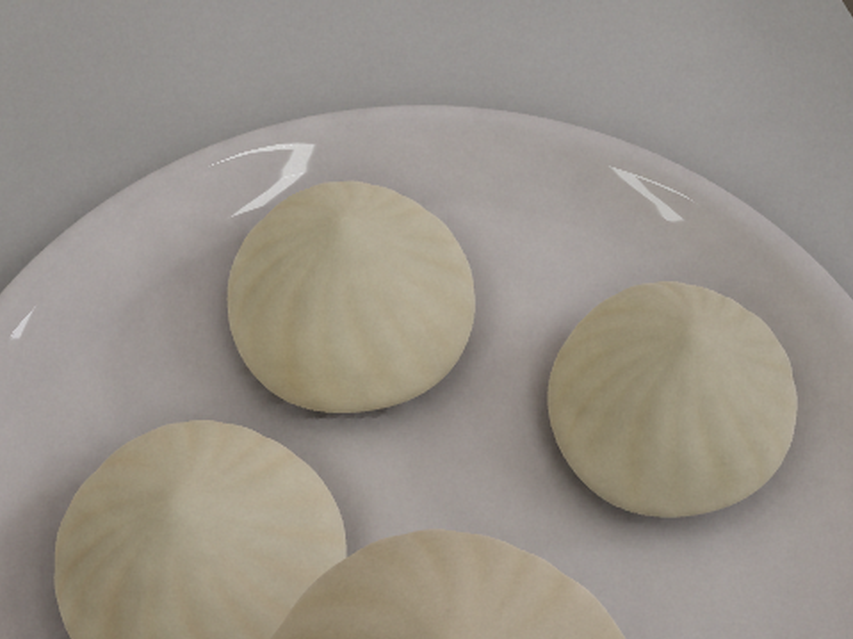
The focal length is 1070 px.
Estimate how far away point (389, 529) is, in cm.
33.5
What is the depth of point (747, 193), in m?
0.415
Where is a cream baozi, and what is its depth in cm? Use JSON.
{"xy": [349, 296], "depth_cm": 32.5}
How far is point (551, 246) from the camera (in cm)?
38.9
